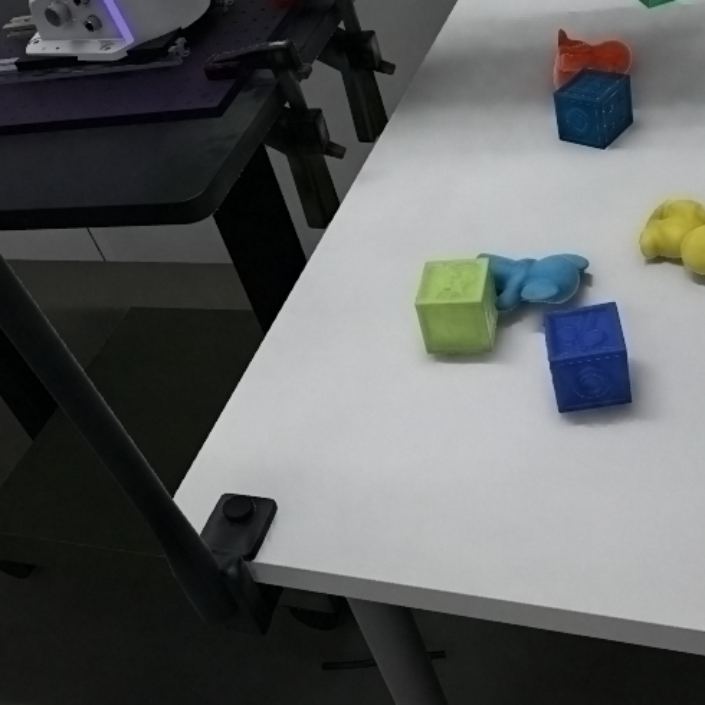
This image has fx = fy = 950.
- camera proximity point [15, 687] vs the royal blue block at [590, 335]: The royal blue block at [590, 335].
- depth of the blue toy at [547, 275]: 29.7 inches.
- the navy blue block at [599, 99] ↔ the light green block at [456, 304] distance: 11.9 inches.
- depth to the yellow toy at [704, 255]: 28.9 inches.
